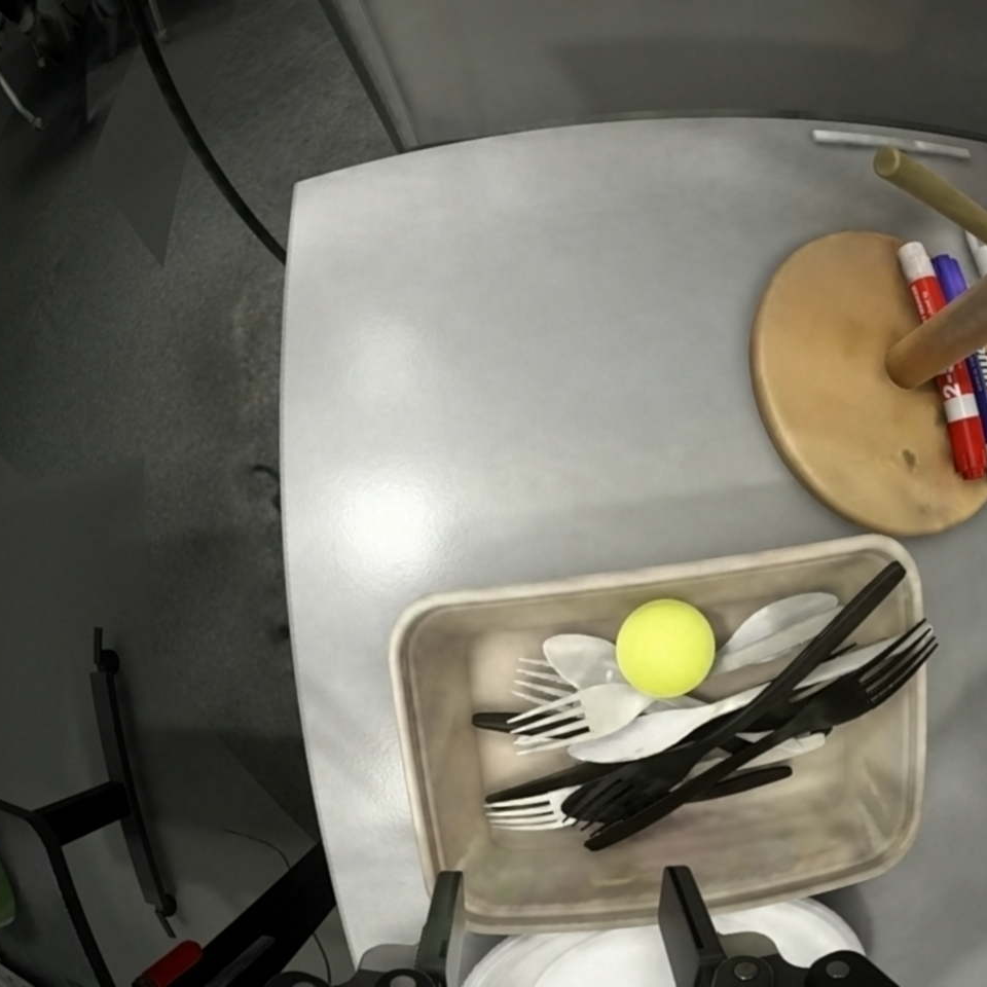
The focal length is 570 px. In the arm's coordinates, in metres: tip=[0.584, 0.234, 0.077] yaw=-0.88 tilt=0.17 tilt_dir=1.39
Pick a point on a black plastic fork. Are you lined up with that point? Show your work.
Black plastic fork: at (658, 777)
Where the gripper would land: (577, 752)
Gap right in the picture ≈ 0.036 m
Gap up in the picture ≈ -0.005 m
Picture right, in the arm's axes = (cos(yaw), sin(yaw)) = (cos(-0.88), sin(-0.88)) = (0.637, -0.771)
Picture up, in the arm's axes = (-sin(yaw), cos(yaw)) = (0.771, 0.637)
Move = gap right * picture right + gap up * picture up = 0.036 * (0.637, -0.771) + (-0.005) * (0.771, 0.637) = (0.019, -0.031) m
Goal = tip + move = (0.584, 0.234) + (0.019, -0.031) = (0.603, 0.203) m
Distance to move = sqrt(0.019^2 + (-0.031)^2) = 0.036 m
Lined up (within 0.02 m)? 0.036 >= 0.02, so no
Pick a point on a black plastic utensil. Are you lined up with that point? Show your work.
Black plastic utensil: at (773, 772)
Where the gripper would land: (577, 752)
Gap right in the picture ≈ 0.094 m
Gap up in the picture ≈ -0.012 m
Picture right, in the arm's axes = (cos(yaw), sin(yaw)) = (cos(-0.88), sin(-0.88)) = (0.637, -0.771)
Picture up, in the arm's axes = (-sin(yaw), cos(yaw)) = (0.771, 0.637)
Move = gap right * picture right + gap up * picture up = 0.094 * (0.637, -0.771) + (-0.012) * (0.771, 0.637) = (0.051, -0.080) m
Goal = tip + move = (0.584, 0.234) + (0.051, -0.080) = (0.635, 0.154) m
Distance to move = sqrt(0.051^2 + (-0.080)^2) = 0.095 m
Lined up (within 0.02 m)? 0.095 >= 0.02, so no
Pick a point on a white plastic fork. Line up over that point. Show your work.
White plastic fork: at (559, 798)
Where the gripper would land: (577, 752)
Gap right in the picture ≈ -0.007 m
Gap up in the picture ≈ -0.018 m
Picture right, in the arm's axes = (cos(yaw), sin(yaw)) = (cos(-0.88), sin(-0.88)) = (0.637, -0.771)
Picture up, in the arm's axes = (-sin(yaw), cos(yaw)) = (0.771, 0.637)
Move = gap right * picture right + gap up * picture up = -0.007 * (0.637, -0.771) + (-0.018) * (0.771, 0.637) = (-0.018, -0.006) m
Goal = tip + move = (0.584, 0.234) + (-0.018, -0.006) = (0.566, 0.228) m
Distance to move = sqrt((-0.018)^2 + (-0.006)^2) = 0.019 m
Lined up before the move (within 0.02 m)? 0.019 < 0.02, so yes
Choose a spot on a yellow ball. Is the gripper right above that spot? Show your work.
Yellow ball: at (674, 638)
Where the gripper would land: (577, 752)
Gap right in the picture ≈ 0.037 m
Gap up in the picture ≈ 0.062 m
Picture right, in the arm's axes = (cos(yaw), sin(yaw)) = (cos(-0.88), sin(-0.88)) = (0.637, -0.771)
Picture up, in the arm's axes = (-sin(yaw), cos(yaw)) = (0.771, 0.637)
Move = gap right * picture right + gap up * picture up = 0.037 * (0.637, -0.771) + 0.062 * (0.771, 0.637) = (0.071, 0.011) m
Goal = tip + move = (0.584, 0.234) + (0.071, 0.011) = (0.655, 0.245) m
Distance to move = sqrt(0.071^2 + 0.011^2) = 0.072 m
Lined up (within 0.02 m)? 0.072 >= 0.02, so no
